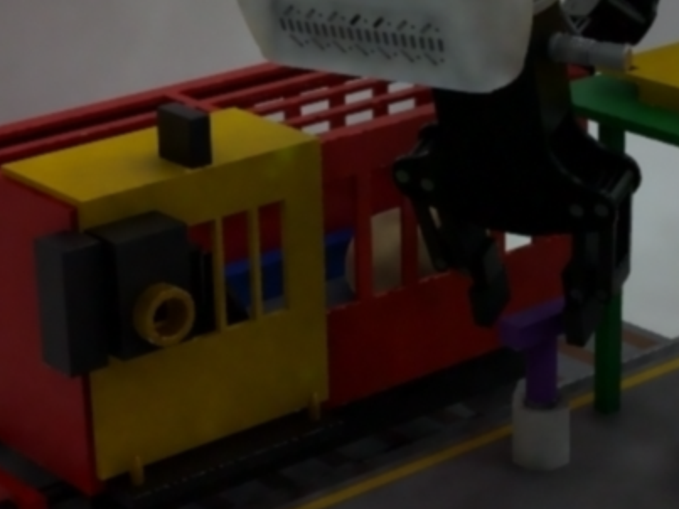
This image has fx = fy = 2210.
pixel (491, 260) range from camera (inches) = 33
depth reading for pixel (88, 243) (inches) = 30
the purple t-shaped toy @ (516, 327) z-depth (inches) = 33
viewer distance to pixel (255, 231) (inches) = 33
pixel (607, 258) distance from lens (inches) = 31
